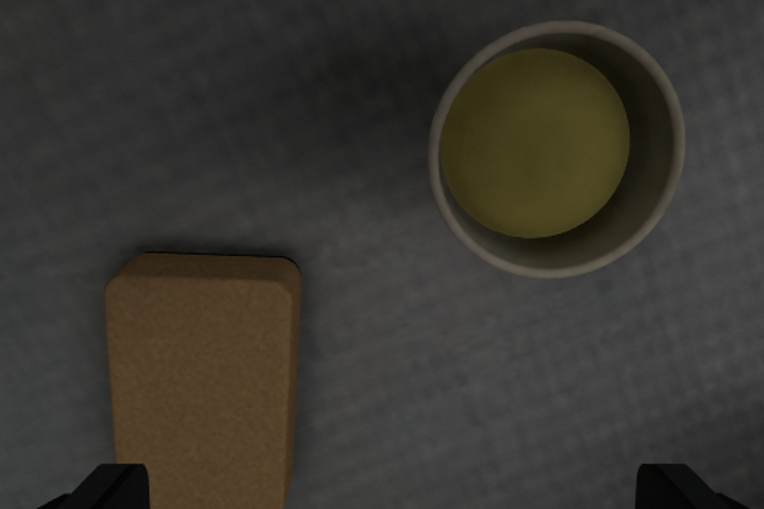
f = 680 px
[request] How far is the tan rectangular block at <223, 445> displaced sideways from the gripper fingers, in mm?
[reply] Just about 66 mm to the left.
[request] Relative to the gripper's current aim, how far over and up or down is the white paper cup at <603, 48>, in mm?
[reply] The move is 60 mm to the right and 94 mm up.
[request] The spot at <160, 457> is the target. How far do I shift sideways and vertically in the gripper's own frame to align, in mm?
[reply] The alignment correction needed for the spot at <160, 457> in the tool frame is 92 mm to the left and 53 mm down.
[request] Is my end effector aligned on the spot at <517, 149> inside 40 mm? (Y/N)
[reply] N
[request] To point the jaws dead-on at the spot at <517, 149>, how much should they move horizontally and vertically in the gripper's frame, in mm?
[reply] The sideways and vertical offset from the gripper's axis to the spot at <517, 149> is 36 mm to the right and 66 mm up.
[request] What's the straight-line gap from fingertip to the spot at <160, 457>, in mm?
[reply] 176 mm.
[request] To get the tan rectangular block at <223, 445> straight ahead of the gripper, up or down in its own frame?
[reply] In the end effector's frame, pointing straight at the tan rectangular block at <223, 445> requires the gripper to move down.
